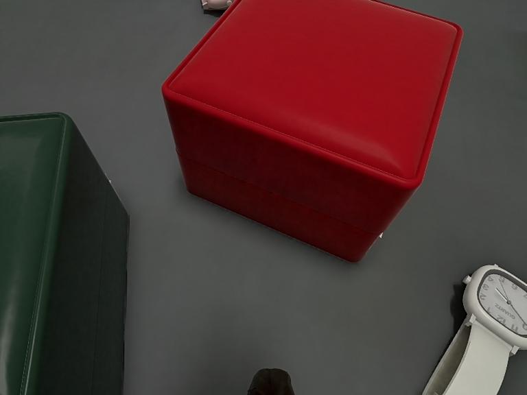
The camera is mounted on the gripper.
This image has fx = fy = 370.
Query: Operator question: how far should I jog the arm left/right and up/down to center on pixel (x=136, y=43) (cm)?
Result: 9.8 centimetres left; 7.0 centimetres up
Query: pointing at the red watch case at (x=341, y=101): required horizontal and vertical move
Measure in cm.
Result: 2.6 centimetres right; 5.7 centimetres up
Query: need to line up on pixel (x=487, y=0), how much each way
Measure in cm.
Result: 18.5 centimetres right; 10.1 centimetres up
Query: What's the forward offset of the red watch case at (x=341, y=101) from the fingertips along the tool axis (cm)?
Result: 7.4 centimetres
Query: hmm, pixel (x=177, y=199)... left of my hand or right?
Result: left
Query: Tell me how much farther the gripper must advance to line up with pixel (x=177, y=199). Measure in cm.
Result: 11.8 centimetres
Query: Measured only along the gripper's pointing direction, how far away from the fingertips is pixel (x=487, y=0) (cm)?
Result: 29.5 centimetres
